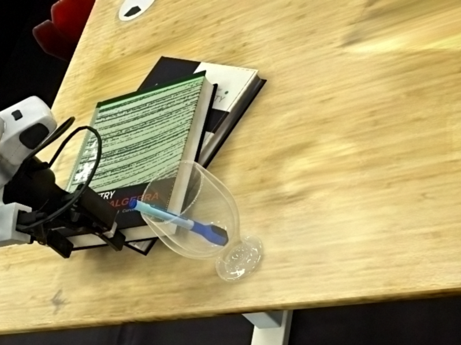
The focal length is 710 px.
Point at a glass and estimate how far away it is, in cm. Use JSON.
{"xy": [208, 205], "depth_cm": 69.1}
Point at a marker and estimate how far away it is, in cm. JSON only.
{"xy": [150, 208], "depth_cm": 71.6}
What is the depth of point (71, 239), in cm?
92.6
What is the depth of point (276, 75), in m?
0.938
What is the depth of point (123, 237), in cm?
87.0
